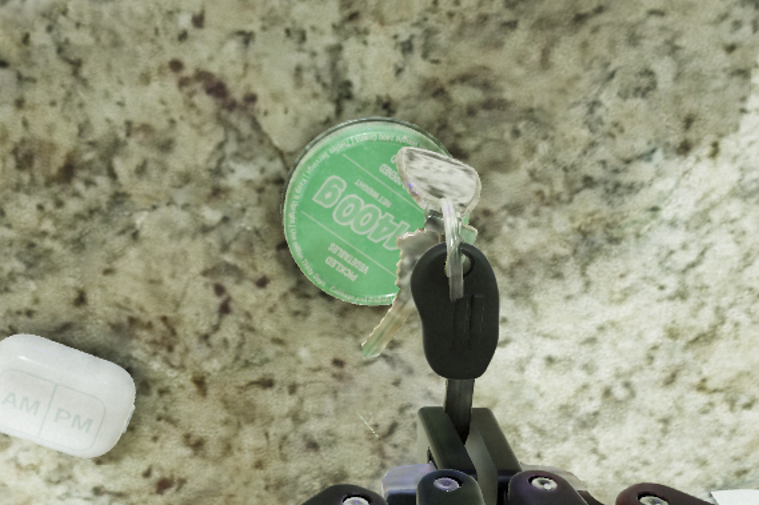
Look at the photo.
The small white case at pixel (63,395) appears at a camera distance of 25 centimetres.
The off-center distance of the small white case from the gripper centerline is 14 centimetres left.
